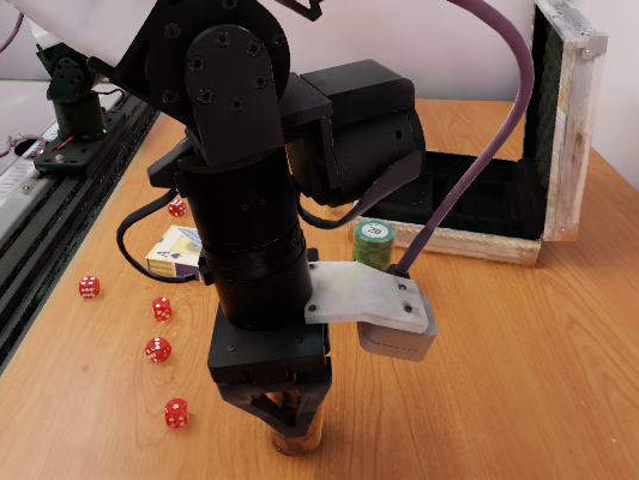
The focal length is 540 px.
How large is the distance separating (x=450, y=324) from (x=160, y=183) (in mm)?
339

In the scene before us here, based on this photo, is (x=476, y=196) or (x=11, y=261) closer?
(x=11, y=261)

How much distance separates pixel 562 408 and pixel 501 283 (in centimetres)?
15.9

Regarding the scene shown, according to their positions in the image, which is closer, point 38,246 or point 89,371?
point 89,371

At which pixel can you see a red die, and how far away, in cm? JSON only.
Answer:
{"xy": [173, 409], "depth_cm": 39.8}

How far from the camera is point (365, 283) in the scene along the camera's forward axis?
0.33m

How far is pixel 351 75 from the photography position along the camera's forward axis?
0.28 meters

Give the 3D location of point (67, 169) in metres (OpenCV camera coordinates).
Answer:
(-0.334, -0.093, 0.706)

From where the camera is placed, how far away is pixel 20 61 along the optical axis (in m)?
1.03

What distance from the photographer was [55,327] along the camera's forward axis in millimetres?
485

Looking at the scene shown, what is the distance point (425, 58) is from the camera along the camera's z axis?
1.04m

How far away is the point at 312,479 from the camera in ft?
1.23

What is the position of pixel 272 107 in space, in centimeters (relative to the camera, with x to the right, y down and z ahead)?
(-2.0, -5.6, 22.8)

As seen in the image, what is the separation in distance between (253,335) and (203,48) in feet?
0.54

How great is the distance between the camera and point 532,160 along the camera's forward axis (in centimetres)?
72.3

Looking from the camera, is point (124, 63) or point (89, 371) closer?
point (124, 63)

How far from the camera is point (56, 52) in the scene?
2.241 ft

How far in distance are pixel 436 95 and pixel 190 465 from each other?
89.8cm
